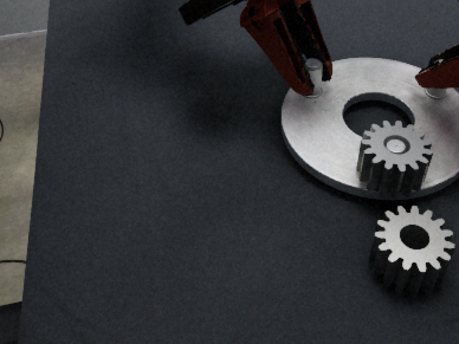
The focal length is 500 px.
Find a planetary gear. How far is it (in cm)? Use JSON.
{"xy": [374, 163], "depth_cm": 28.4}
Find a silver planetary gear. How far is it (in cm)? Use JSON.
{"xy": [420, 246], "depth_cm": 27.6}
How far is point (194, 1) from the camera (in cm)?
30.7
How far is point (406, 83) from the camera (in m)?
0.379
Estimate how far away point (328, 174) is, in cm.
31.1
